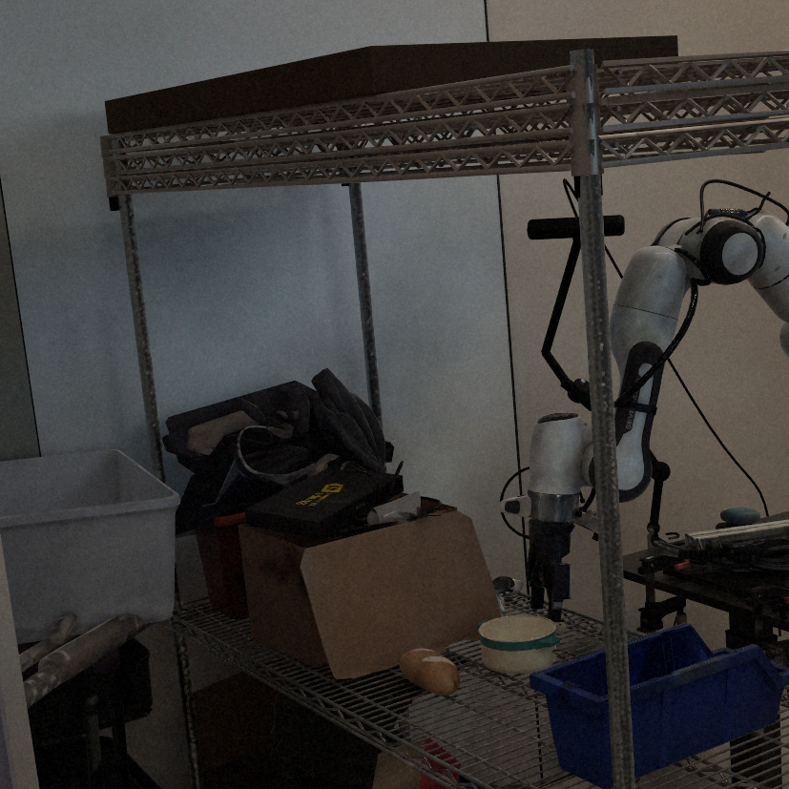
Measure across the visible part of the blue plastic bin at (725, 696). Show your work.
Actual size ≈ 17.7 cm
Opposite edges: (677, 624), (722, 743)
Size in pixels = √((722 − 677)² + (743 − 624)²) = 127 px
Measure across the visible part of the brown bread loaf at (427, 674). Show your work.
Actual size ≈ 6.1 cm
Opposite edges: (421, 687), (440, 653)
Size in pixels = √((440 − 421)² + (687 − 653)²) = 39 px
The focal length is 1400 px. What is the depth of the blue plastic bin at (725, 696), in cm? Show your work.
Depth = focal length × actual size / size in pixels = 1400 × 17.7 / 127 = 195.1 cm
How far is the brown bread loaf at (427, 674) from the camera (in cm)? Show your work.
Depth = focal length × actual size / size in pixels = 1400 × 6.1 / 39 = 219.0 cm
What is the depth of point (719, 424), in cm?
362.0
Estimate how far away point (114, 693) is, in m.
2.332
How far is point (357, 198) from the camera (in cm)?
282.8
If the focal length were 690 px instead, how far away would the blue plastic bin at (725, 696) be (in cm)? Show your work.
Depth = focal length × actual size / size in pixels = 690 × 17.7 / 127 = 96.2 cm
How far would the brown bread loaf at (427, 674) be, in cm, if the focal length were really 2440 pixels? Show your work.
Depth = focal length × actual size / size in pixels = 2440 × 6.1 / 39 = 381.6 cm
